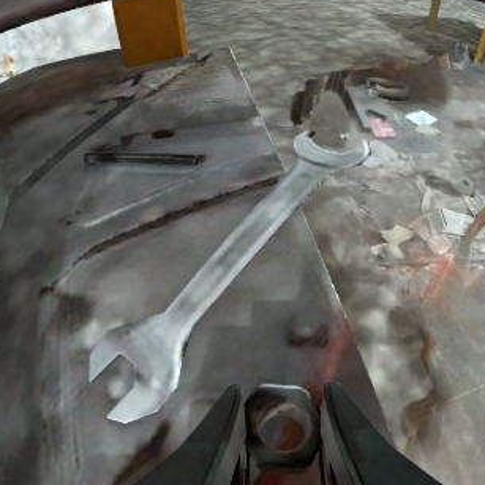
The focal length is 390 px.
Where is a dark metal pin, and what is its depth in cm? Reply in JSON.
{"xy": [142, 158], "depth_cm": 18.9}
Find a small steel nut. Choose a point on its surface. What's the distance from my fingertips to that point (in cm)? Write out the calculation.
Where the fingertips would meet: pixel (281, 404), depth ≈ 9.8 cm
Small steel nut: pixel (302, 403), depth ≈ 9.0 cm
Forward = object depth − fingertip depth = 9.0 − 9.8 = -0.8 cm
Right of the fingertips ≈ 0.5 cm
Down from the fingertips ≈ -0.3 cm
Distance = √(forward² + right² + down²) = √((-0.8)² + 0.5² + (-0.3)²) = 1.0 cm
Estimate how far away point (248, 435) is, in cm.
8.5
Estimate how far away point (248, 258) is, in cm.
15.9
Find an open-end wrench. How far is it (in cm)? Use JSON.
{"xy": [150, 354], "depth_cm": 13.4}
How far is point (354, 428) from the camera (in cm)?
7.2
